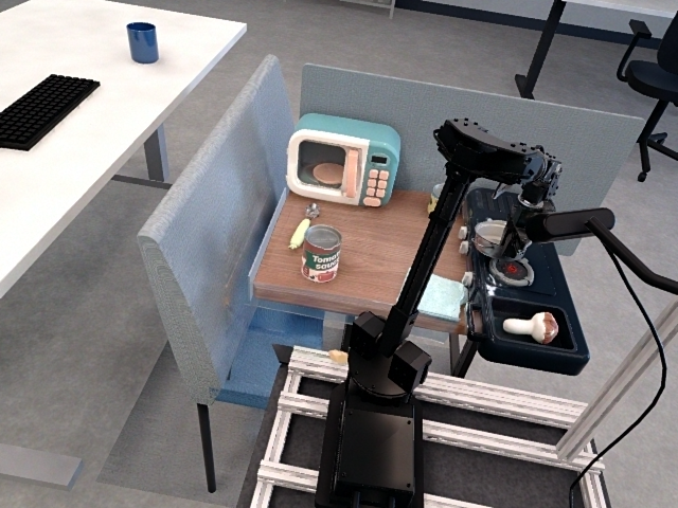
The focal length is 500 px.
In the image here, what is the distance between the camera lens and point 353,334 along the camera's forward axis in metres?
0.643

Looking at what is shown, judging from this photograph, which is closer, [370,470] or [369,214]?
[370,470]

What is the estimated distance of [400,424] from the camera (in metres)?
0.620

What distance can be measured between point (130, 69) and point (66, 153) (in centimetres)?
48.1

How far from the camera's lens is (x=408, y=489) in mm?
559

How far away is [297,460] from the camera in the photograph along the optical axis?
2.249ft

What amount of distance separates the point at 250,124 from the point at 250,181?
5.10 inches

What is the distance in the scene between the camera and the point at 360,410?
24.80 inches

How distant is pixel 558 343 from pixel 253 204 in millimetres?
664

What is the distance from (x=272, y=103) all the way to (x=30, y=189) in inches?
22.68

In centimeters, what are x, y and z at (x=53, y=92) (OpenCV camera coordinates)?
(-70.6, -39.9, 123.4)

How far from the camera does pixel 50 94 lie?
122.6cm

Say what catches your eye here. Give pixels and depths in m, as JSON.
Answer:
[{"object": "blue cup", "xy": [139, 52], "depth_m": 1.440}, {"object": "computer keyboard", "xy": [27, 111], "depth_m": 1.144}, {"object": "tomato sauce can", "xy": [320, 257], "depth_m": 0.862}, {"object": "yellow green toy vegetable", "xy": [297, 241], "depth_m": 0.960}]

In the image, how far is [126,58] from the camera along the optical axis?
4.866ft

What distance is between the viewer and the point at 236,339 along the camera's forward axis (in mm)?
1002

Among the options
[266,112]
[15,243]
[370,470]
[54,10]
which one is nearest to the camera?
[370,470]

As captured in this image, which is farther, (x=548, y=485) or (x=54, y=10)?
(x=54, y=10)

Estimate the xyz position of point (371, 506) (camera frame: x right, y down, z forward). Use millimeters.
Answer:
(38, 294, 580)
